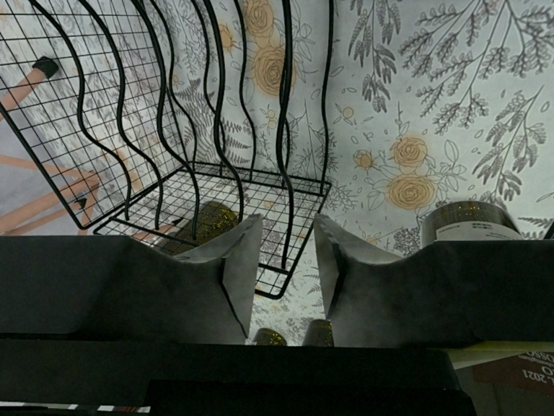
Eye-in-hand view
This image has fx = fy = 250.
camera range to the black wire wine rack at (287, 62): 0.116 metres
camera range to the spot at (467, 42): 0.166 metres
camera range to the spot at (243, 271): 0.101 metres
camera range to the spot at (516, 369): 0.113 metres
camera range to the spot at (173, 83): 0.275 metres
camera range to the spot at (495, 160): 0.197 metres
